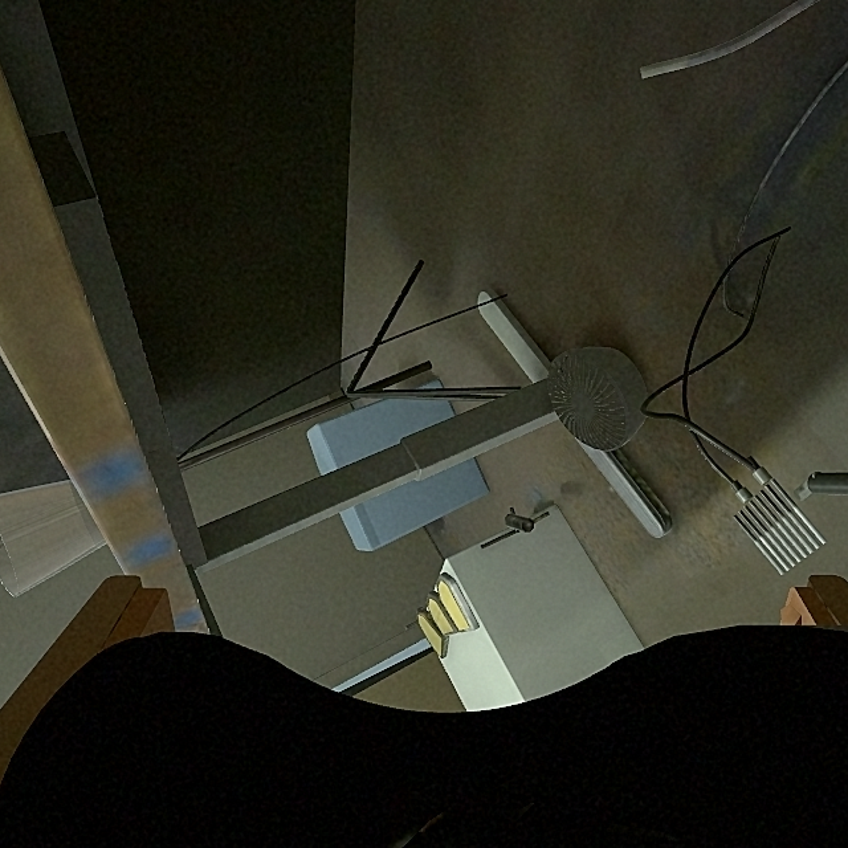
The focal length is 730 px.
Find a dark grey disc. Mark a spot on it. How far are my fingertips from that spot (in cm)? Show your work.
Where the fingertips would meet: at (474, 624), depth ≈ 8.9 cm
Dark grey disc: at (615, 399), depth ≈ 130.5 cm
Forward = object depth − fingertip depth = 130.5 − 8.9 = 121.6 cm
Right of the fingertips ≈ 29.7 cm
Down from the fingertips ≈ -6.8 cm
Straight-line distance = √(forward² + right² + down²) = √(121.6² + 29.7² + (-6.8)²) = 125.4 cm
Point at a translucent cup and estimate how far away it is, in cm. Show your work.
Position in the image: (58, 524)
Opposite edges: (13, 490), (59, 571)
Span in pixels = √((59 − 13)² + (571 − 490)²) = 93 px
Real span ≈ 8.1 cm
Distance from the camera = focal length × real span ÷ span in pixels = 730 × 8.1 ÷ 93 = 63.6 cm
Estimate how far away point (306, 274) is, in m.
1.351
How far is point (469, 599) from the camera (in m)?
1.629
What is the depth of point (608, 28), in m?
1.111
